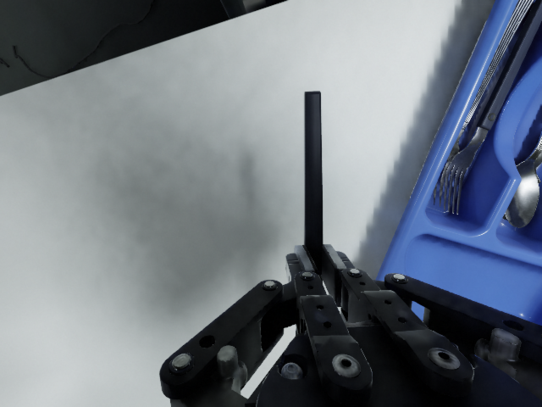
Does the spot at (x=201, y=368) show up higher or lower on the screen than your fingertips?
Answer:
In the camera image, the spot at (x=201, y=368) appears lower than the fingertips.
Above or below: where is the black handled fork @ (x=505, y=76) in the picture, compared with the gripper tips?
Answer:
In the picture, the black handled fork @ (x=505, y=76) is above the gripper tips.
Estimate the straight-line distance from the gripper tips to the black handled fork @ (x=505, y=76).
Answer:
24.5cm from the fingertips.
